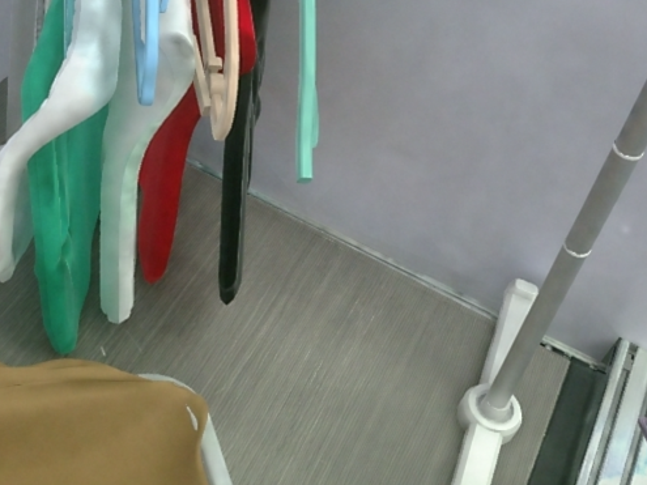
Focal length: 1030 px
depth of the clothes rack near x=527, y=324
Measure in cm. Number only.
89.4
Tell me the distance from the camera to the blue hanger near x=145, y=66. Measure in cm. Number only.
66.5
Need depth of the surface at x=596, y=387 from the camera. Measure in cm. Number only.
107.4
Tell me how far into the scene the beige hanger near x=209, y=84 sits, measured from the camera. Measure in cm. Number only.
71.4
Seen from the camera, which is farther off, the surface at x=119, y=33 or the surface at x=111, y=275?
surface at x=111, y=275
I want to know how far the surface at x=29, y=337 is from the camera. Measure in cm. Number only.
94.9
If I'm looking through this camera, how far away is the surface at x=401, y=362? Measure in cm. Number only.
103.0
